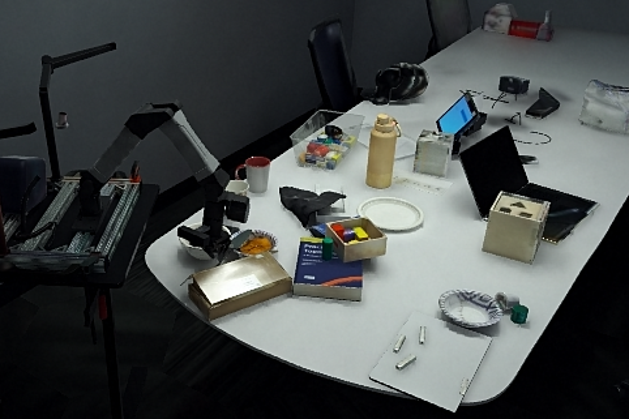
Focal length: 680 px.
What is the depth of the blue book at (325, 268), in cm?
189.6
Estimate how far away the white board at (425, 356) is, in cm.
152.8
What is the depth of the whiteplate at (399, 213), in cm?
218.2
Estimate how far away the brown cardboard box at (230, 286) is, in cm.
187.2
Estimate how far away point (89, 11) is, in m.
3.025
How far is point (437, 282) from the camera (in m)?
1.896
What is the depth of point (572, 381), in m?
2.610
